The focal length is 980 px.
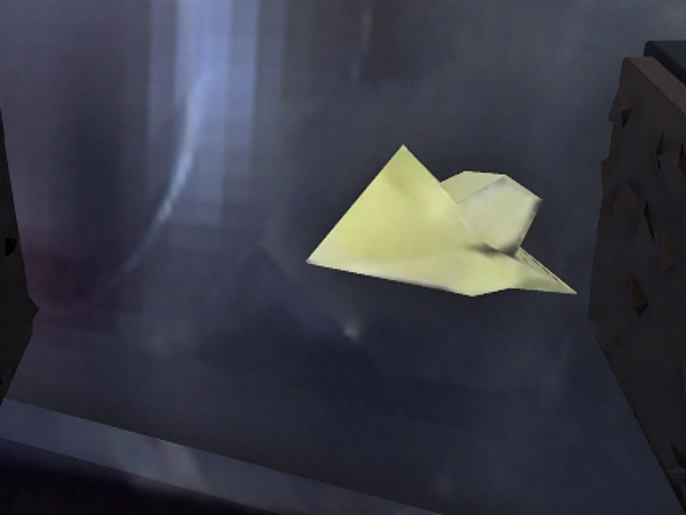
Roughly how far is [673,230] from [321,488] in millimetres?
67

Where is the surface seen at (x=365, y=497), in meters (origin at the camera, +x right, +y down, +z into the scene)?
(0.003, 0.029, 0.120)

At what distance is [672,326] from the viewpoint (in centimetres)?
6.6

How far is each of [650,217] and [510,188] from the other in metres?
0.033

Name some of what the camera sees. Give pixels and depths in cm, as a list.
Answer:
- yellow scrap [411,220]: 10.5 cm

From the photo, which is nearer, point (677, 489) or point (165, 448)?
point (677, 489)

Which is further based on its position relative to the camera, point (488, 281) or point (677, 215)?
point (488, 281)

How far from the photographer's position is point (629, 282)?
75 millimetres

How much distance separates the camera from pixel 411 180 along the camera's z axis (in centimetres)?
10.5

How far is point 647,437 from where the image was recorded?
0.238ft

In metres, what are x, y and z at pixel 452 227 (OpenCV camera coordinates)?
(0.012, -0.003, 0.105)

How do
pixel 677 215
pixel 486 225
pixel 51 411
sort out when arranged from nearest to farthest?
pixel 677 215
pixel 486 225
pixel 51 411

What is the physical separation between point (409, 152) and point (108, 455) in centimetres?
5.2

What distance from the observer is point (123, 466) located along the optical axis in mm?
117

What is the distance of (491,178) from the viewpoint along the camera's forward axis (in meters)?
0.104

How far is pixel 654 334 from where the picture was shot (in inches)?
2.76

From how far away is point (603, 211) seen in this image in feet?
0.263
